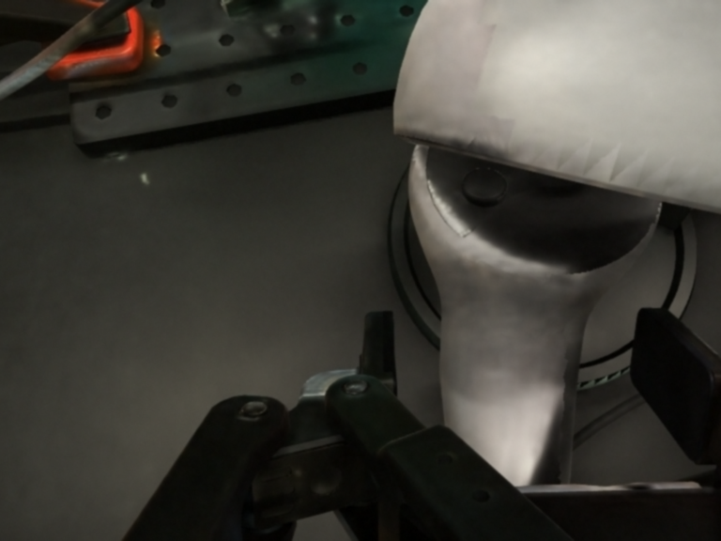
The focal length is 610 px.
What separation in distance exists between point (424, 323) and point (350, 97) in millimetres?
97

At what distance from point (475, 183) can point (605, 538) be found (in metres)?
0.075

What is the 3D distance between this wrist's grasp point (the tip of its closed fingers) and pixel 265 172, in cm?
12.6

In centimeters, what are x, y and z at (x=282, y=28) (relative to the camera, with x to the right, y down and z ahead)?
(-3.2, -10.1, 25.9)

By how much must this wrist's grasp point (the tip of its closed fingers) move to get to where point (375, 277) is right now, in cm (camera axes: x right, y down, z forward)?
(-3.6, -1.4, 6.3)

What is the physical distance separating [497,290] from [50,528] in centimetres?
16.4

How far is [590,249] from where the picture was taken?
4.95 inches

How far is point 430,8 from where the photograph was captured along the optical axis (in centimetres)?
11.1

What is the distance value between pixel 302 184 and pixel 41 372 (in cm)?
11.4

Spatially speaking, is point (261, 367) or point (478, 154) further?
point (261, 367)

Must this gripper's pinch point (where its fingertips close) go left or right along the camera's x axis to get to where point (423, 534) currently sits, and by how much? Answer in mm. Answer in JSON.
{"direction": "left", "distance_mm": 31}

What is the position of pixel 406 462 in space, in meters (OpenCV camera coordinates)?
(0.007, 0.028, 0.088)

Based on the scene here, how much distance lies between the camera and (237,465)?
0.095 meters

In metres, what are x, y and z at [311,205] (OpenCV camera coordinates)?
(-0.019, -0.025, 0.239)

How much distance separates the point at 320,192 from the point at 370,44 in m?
0.067

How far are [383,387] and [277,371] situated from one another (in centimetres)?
10.8

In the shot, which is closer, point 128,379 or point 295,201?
point 128,379

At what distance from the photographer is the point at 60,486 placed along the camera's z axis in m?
0.205

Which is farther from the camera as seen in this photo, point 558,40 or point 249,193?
point 249,193

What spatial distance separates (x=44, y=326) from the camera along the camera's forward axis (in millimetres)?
225

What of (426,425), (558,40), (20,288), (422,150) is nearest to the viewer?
(558,40)

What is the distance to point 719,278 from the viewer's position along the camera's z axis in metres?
0.223

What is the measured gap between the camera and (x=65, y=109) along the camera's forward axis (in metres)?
0.259

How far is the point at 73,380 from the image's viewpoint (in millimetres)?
218

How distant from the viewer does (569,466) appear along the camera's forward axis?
15.3cm

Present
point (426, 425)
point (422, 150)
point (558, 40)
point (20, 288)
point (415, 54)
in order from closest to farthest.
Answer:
point (558, 40) → point (415, 54) → point (422, 150) → point (426, 425) → point (20, 288)

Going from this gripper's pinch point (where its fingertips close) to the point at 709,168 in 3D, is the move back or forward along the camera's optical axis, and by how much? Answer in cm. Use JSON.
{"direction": "back", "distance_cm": 8.0}
